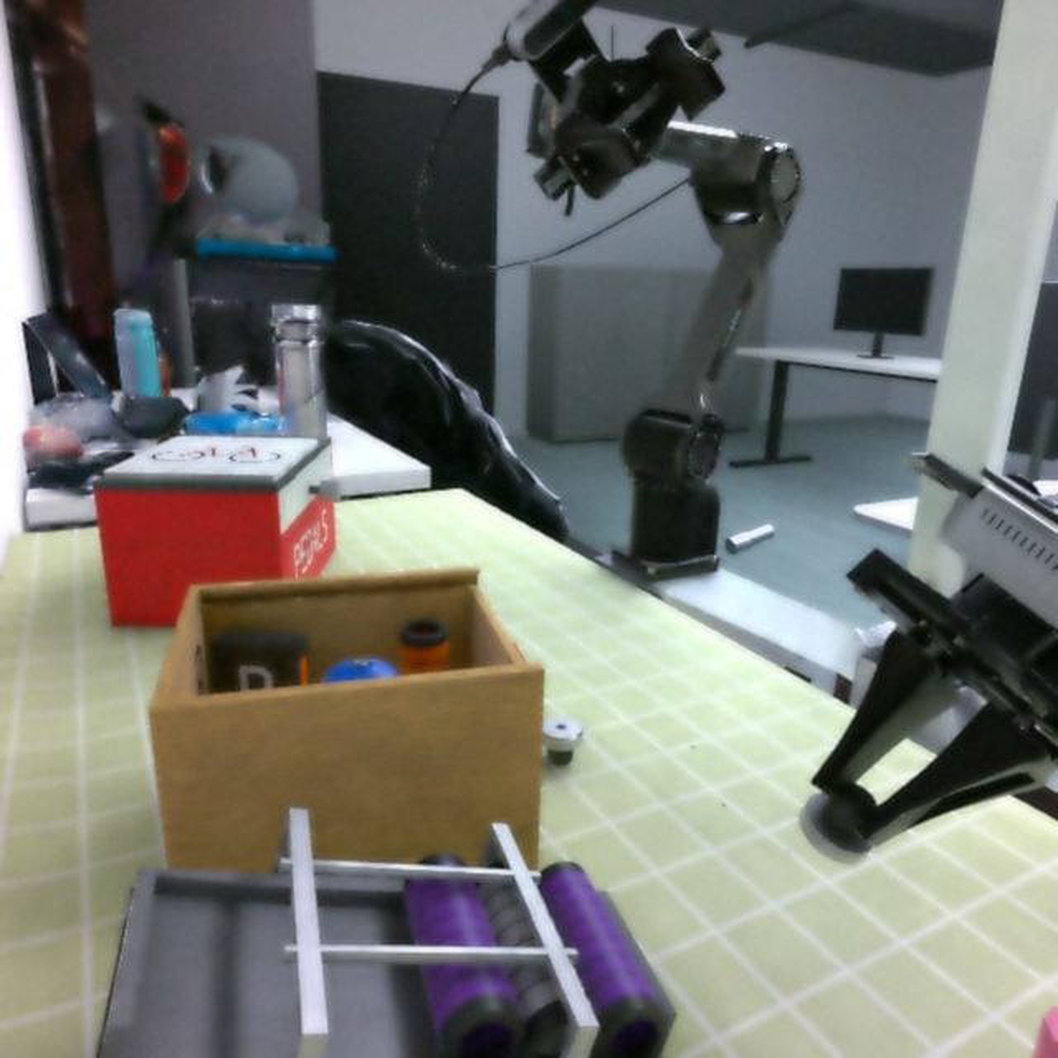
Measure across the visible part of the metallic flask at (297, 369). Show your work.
Real span ≈ 7.9 cm
Edges: (276, 370), (323, 369)
Span in the image = √((323 - 276)² + (370 - 369)²) = 47 px
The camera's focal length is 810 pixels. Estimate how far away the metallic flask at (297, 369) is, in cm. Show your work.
Distance = focal length · real span / span in the image = 810 · 7.9 / 47 = 136.1 cm
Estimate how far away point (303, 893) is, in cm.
29.3
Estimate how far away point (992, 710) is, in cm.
29.4
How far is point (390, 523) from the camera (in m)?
1.070
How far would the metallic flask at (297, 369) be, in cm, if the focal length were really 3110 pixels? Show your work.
Distance = focal length · real span / span in the image = 3110 · 7.9 / 47 = 522.7 cm
